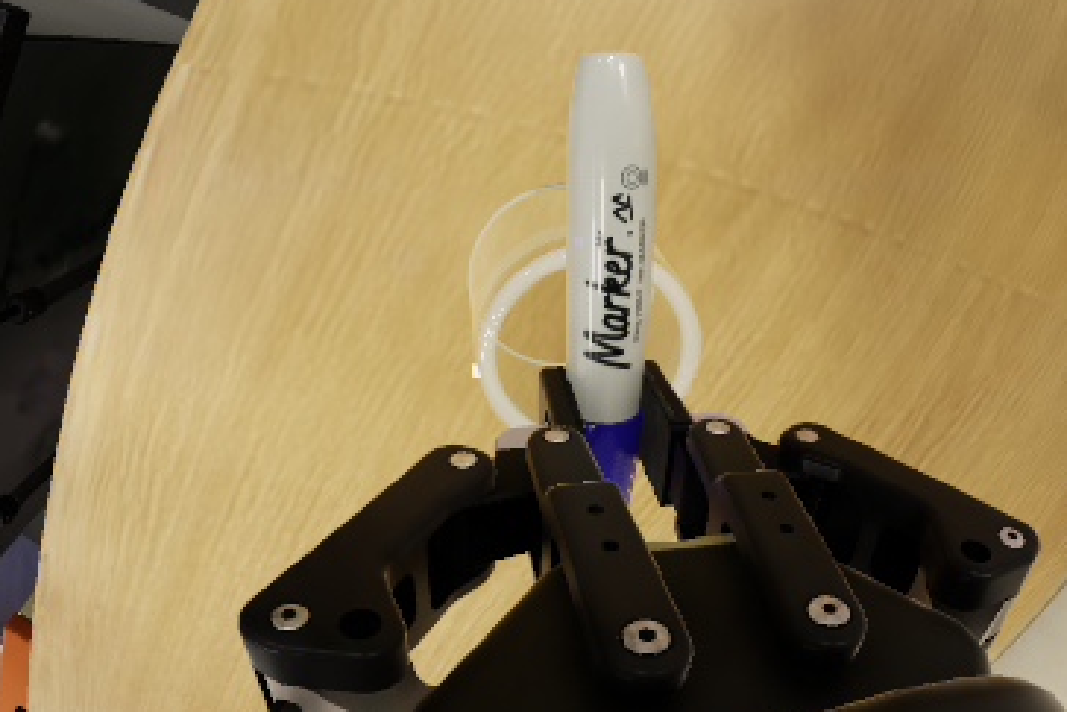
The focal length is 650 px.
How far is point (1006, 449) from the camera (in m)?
0.302
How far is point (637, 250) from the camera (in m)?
0.138
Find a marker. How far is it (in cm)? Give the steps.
Pixel: (608, 215)
Endpoints: (566, 279), (650, 279)
Span in the image = 650 - 566 = 84 px
True span: about 1.9 cm
Depth = focal length * true span / span in the image = 650 * 1.9 / 84 = 14.7 cm
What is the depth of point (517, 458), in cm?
12.9
